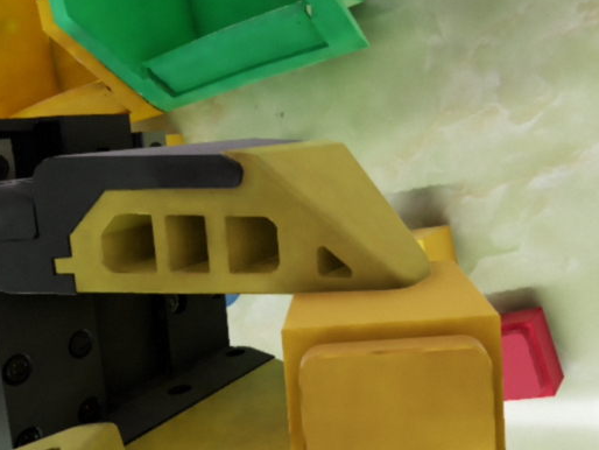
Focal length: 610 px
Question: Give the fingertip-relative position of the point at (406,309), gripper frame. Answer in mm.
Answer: right: 5 millimeters; up: 19 millimeters; forward: 6 millimeters

